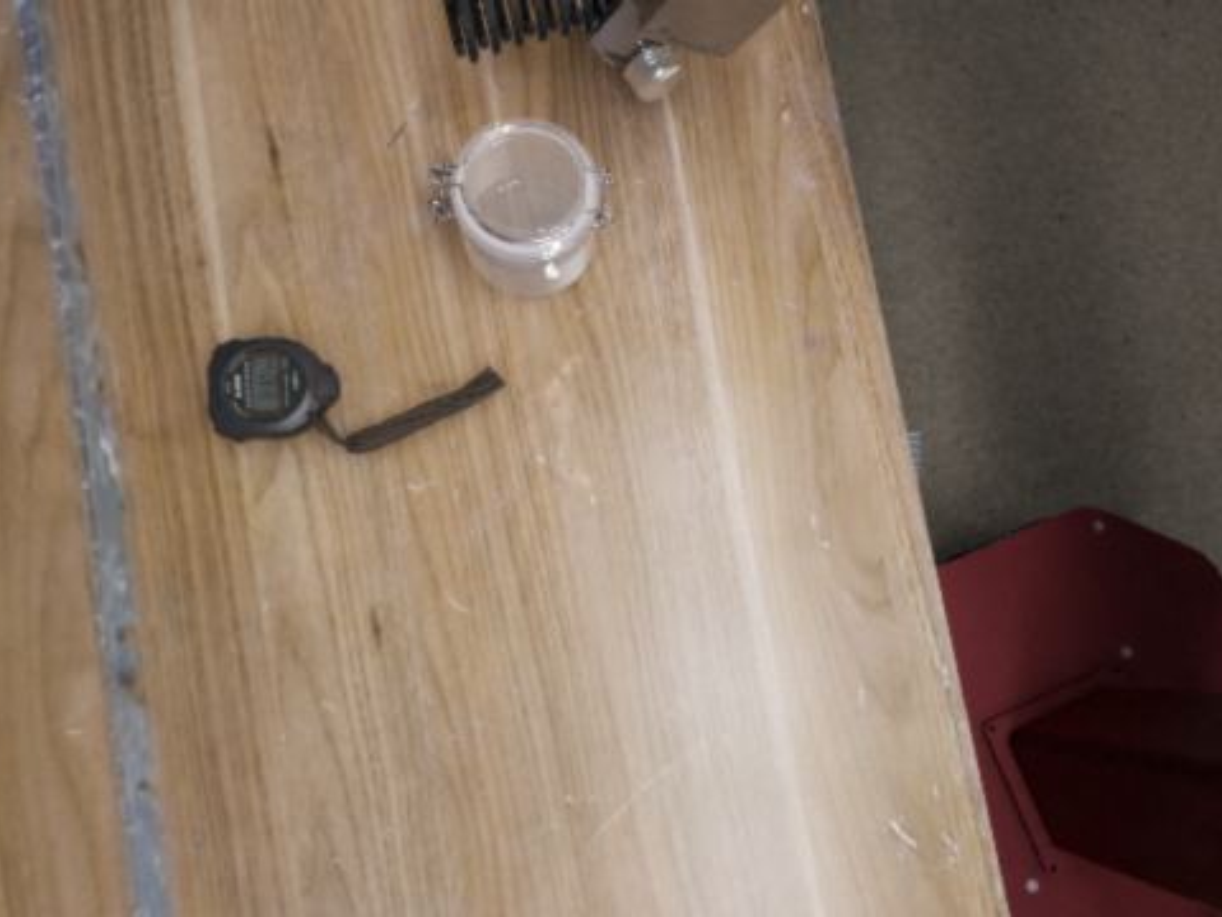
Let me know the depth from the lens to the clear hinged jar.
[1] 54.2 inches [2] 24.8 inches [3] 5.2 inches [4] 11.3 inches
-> 2
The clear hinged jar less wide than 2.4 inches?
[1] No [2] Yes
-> 1
